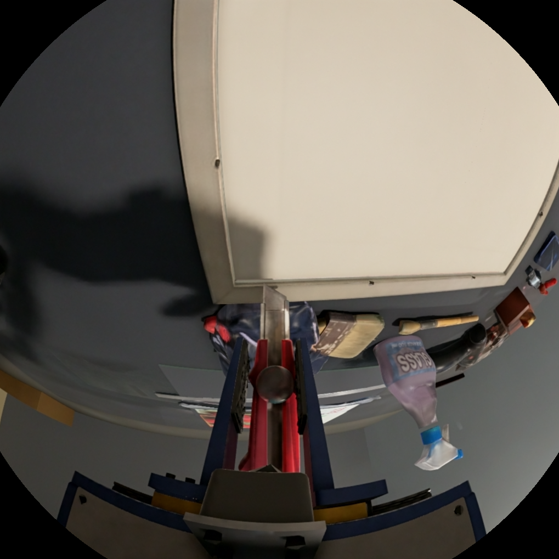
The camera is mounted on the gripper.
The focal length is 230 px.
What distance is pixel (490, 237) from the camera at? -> 6.2 inches
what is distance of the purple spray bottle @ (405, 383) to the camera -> 9.6 inches
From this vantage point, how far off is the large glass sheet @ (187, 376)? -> 12.8 inches
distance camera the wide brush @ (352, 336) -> 9.3 inches
